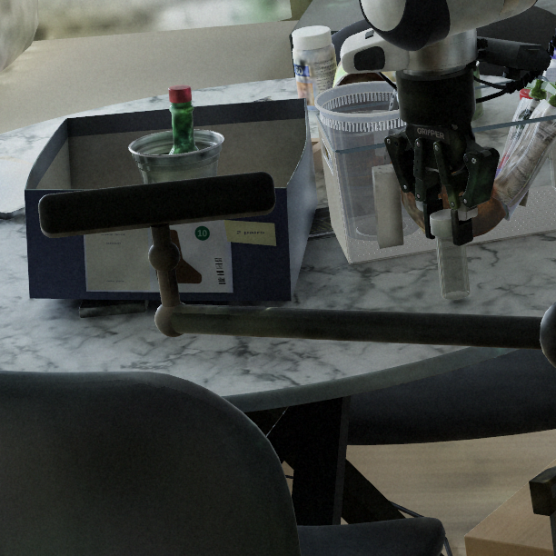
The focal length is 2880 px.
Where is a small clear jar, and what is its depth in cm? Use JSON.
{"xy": [451, 272], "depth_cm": 280.7}
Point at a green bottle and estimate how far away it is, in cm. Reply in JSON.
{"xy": [186, 123], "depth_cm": 299.1}
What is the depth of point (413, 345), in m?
2.73
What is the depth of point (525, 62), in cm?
275.4
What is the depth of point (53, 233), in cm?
211.4
